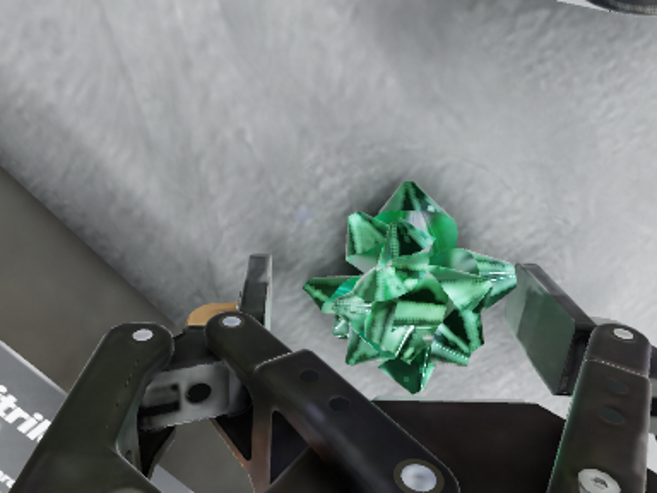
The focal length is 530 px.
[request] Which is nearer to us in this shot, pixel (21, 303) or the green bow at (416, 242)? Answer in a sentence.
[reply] Pixel (21, 303) is closest.
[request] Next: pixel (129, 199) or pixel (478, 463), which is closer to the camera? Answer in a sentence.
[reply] Pixel (478, 463) is closer.
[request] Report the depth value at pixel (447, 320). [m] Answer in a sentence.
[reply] Its depth is about 0.148 m.
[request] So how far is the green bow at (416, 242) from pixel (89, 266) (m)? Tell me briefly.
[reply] roughly 0.103 m
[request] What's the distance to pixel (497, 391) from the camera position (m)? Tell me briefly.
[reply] Maybe 0.203 m.
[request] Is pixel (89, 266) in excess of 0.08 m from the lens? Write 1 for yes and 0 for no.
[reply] 1
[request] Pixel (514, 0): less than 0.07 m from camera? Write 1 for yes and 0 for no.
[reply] 0
